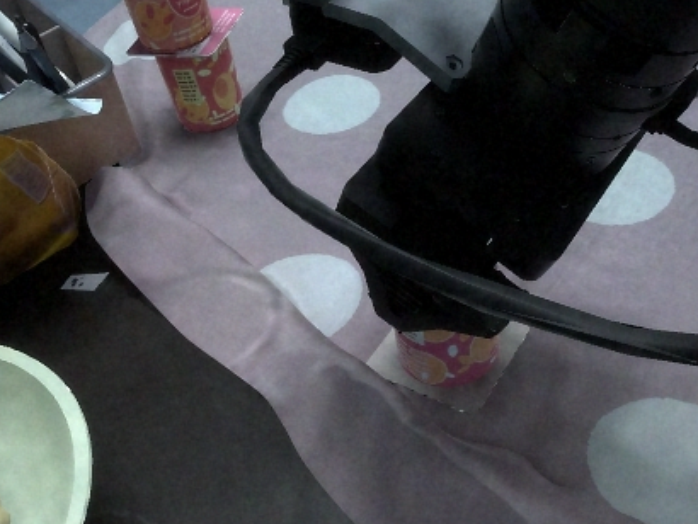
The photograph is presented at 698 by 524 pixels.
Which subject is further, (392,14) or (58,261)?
(58,261)

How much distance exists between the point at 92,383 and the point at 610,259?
0.282m

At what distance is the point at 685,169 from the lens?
17.43 inches

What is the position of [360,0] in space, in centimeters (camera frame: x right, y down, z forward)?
(0.4, -8.1, 24.5)

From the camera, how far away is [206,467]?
0.339 metres

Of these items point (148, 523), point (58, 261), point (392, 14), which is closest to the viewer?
point (392, 14)

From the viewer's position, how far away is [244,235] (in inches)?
17.96

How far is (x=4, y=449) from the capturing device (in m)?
0.335

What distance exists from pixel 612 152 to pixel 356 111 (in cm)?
32.7

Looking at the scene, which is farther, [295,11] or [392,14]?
[295,11]

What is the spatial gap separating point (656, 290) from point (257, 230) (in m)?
0.230

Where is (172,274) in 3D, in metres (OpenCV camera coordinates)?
(-0.100, 0.008, 0.427)

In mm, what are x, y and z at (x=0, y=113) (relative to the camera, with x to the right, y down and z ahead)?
(-158, -66, 354)

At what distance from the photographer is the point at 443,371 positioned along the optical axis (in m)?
0.341

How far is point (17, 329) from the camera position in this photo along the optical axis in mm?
426

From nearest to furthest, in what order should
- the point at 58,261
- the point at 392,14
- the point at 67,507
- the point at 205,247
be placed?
the point at 392,14, the point at 67,507, the point at 205,247, the point at 58,261

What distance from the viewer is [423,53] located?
0.233 m

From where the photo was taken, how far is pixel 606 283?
386mm

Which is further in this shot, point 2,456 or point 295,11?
point 2,456

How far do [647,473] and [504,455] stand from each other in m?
0.059

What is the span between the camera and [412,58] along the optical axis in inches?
9.32

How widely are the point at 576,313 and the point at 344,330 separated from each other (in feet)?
0.781

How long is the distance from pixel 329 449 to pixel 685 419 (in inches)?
6.23
